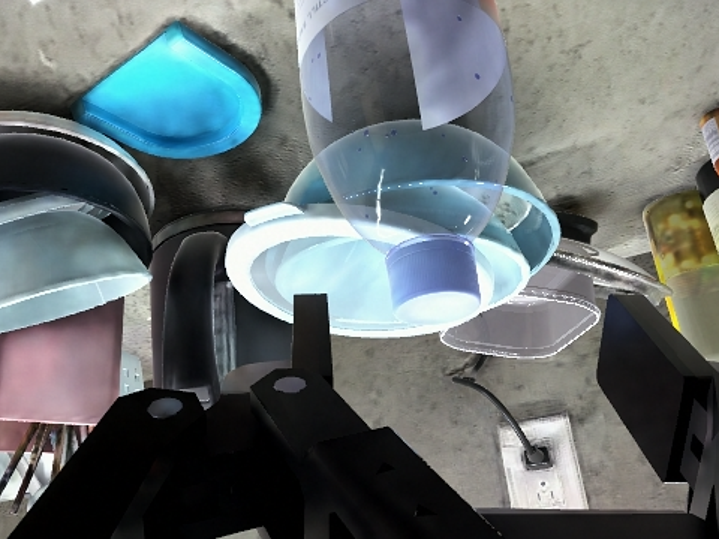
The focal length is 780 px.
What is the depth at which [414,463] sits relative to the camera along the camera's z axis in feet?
0.312

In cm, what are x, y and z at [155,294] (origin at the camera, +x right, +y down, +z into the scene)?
(-17.7, 2.1, 67.1)

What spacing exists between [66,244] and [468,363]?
0.484m

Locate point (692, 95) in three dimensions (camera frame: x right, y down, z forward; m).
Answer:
(0.247, -0.129, 0.591)

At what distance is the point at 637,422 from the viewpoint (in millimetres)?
150

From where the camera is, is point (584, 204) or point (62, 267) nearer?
point (62, 267)

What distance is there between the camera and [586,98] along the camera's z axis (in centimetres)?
58.2

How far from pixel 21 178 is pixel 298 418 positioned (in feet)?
1.416

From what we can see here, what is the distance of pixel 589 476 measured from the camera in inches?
30.06

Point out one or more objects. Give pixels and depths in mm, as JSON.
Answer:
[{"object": "bright blue shallow container", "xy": [170, 92], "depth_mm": 526}, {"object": "clear bottle", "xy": [432, 147], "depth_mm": 255}, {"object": "pale blue bowl", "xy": [81, 262], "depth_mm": 501}]

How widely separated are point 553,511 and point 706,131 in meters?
0.578

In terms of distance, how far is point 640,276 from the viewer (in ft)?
2.062

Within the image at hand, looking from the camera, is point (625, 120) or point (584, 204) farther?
point (584, 204)

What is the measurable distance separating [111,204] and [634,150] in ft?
1.363

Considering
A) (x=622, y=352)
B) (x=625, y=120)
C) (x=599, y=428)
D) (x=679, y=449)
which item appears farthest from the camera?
(x=599, y=428)

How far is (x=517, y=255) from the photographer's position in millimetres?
531

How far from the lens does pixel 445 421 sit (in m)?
0.844

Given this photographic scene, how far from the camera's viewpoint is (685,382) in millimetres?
131
